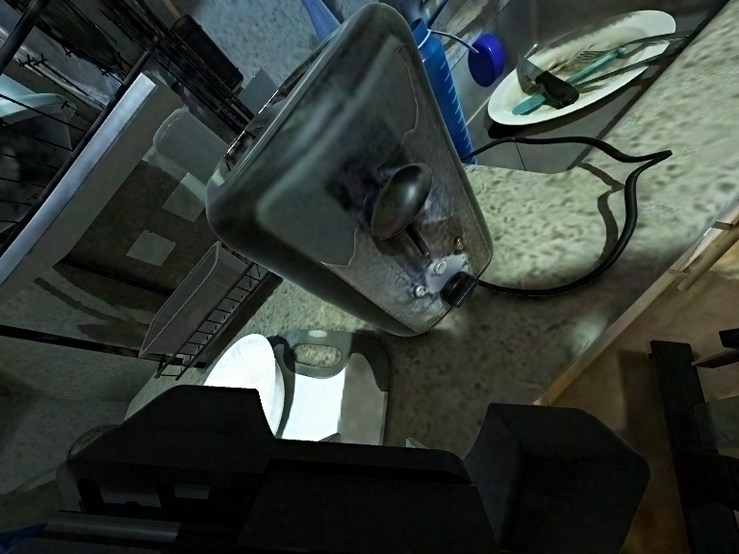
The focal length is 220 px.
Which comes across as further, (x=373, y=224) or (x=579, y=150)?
(x=579, y=150)

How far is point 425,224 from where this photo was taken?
0.425 ft

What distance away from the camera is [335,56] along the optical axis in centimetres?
8.1

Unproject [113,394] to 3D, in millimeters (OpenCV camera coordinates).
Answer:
(-716, 329, 610)

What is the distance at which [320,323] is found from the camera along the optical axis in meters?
0.311

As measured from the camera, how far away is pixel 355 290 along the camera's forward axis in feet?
0.449

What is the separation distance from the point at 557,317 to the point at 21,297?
2.873ft

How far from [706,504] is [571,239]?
890 millimetres

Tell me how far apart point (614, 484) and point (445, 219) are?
126 mm

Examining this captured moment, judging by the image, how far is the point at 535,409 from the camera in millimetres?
42

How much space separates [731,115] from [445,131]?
0.222 metres

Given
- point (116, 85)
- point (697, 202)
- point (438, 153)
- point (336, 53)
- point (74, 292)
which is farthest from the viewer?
point (74, 292)

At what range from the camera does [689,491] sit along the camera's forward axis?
0.523m

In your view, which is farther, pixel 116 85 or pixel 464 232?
pixel 116 85

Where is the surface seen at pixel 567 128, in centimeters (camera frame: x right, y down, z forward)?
(37.3, -28.0, 41.2)

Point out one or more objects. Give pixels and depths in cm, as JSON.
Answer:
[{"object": "toaster", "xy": [415, 229], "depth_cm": 12.7}, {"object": "dirty plate", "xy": [616, 33], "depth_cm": 42.1}, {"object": "metal utensil", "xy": [655, 59], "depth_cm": 33.6}, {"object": "dish rack", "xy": [135, 121], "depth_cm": 25.6}]

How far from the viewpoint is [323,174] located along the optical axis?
8.7 cm

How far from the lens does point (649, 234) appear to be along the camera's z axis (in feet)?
0.500
